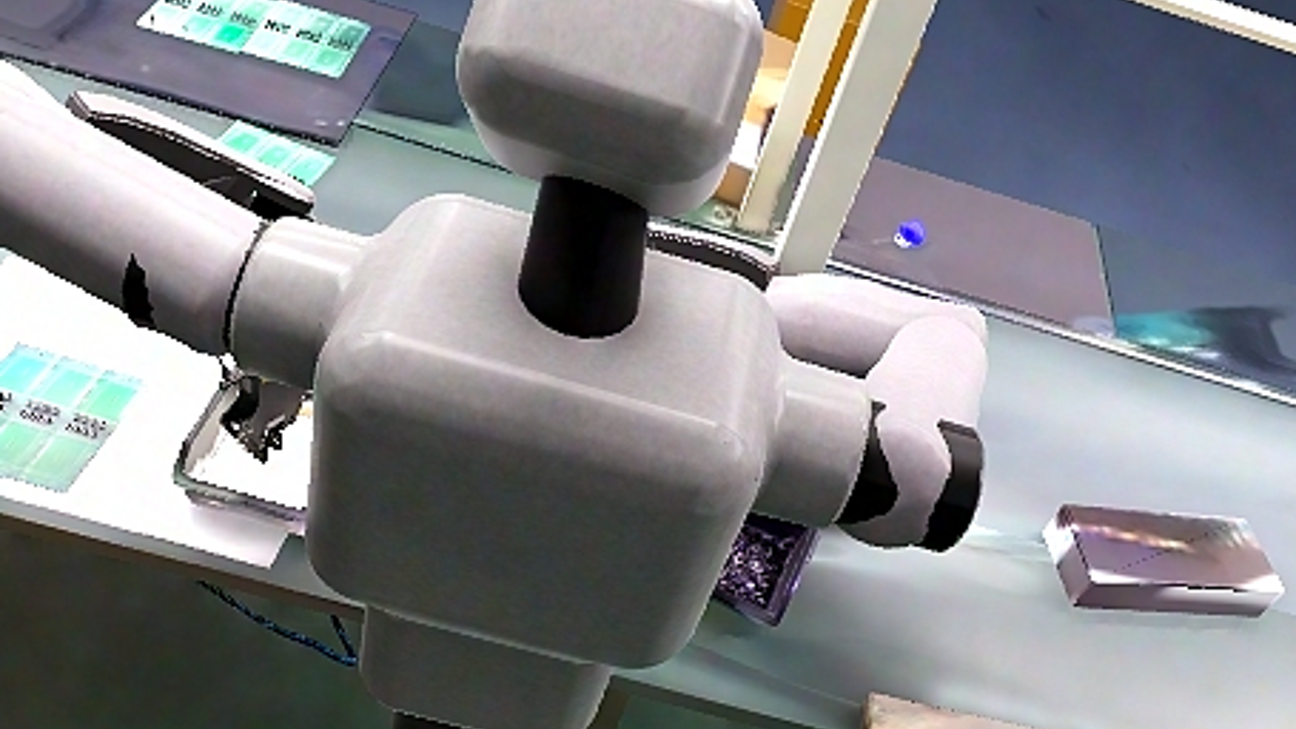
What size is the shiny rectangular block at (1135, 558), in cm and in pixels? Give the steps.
Physical span ≈ 26.9 cm
Endpoints: (1051, 554), (1272, 567)
Apparent span = √((1272 - 1051)² + (567 - 554)²) = 221 px
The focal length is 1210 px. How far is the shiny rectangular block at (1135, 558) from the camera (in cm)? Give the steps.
Distance from the camera = focal length × physical span / apparent span = 1210 × 26.9 / 221 = 147.3 cm
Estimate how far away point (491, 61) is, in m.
0.59
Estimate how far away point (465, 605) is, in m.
0.74
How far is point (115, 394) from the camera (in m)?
1.22
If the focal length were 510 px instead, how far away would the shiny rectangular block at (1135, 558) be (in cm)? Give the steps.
Distance from the camera = focal length × physical span / apparent span = 510 × 26.9 / 221 = 62.1 cm
